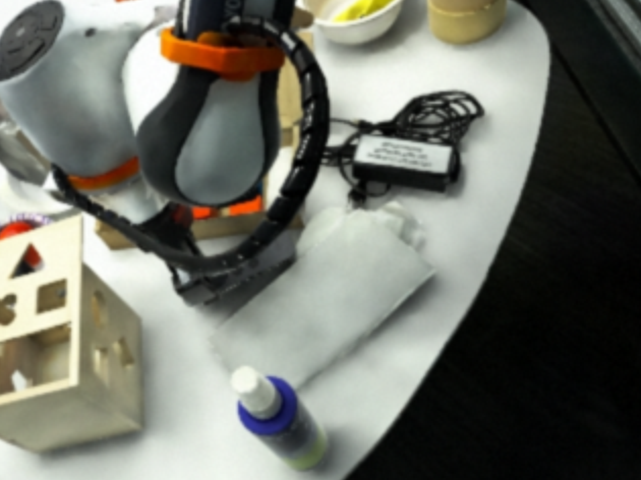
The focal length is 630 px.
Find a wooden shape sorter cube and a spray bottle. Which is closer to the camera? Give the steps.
Wooden shape sorter cube: pixel (88, 397), depth ≈ 59.7 cm
Spray bottle: pixel (298, 432), depth ≈ 52.1 cm
Depths: 52.1 < 59.7
Closer to the camera: spray bottle
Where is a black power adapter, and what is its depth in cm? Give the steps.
Pixel: (426, 167)
Endpoints: (342, 151), (459, 171)
Apparent span = sqrt((459 - 342)^2 + (171 - 151)^2) = 119 px
True span ≈ 13.3 cm
Distance = focal length * true span / apparent span = 630 * 13.3 / 119 = 70.4 cm
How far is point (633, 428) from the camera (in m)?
1.227
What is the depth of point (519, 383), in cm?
133.3
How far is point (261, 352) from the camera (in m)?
0.674
